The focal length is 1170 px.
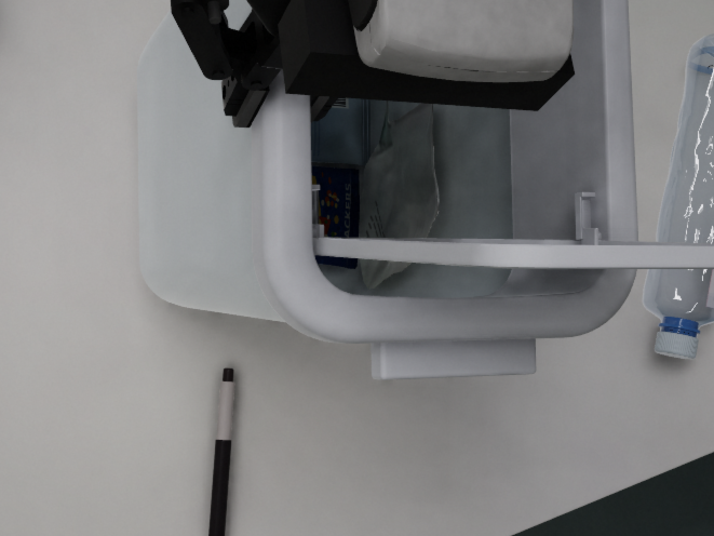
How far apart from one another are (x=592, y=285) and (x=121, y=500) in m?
0.44

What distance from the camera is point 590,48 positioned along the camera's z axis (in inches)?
22.93

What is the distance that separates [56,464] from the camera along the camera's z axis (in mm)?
855

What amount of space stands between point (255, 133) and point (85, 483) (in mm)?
430

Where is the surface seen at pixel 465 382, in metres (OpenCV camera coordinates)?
(0.081, 0.086, 0.883)

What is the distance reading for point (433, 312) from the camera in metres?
0.53

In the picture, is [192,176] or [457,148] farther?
[457,148]

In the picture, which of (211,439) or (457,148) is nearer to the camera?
(457,148)

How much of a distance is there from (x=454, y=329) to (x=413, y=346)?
0.02 m

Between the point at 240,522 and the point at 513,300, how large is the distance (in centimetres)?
39.4

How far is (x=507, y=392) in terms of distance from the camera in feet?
2.90

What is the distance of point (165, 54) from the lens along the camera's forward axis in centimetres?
72.5

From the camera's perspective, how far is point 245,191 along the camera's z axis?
559 mm

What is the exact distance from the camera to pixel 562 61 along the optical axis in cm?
35.2

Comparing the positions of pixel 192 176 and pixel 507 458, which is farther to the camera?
pixel 507 458

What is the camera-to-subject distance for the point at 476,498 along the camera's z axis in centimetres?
87.6

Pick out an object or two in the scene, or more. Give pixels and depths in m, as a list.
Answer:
- crumpled plastic wrapper [389, 185]: 0.810 m

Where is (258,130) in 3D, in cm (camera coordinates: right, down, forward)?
(-4.3, -6.1, 51.4)
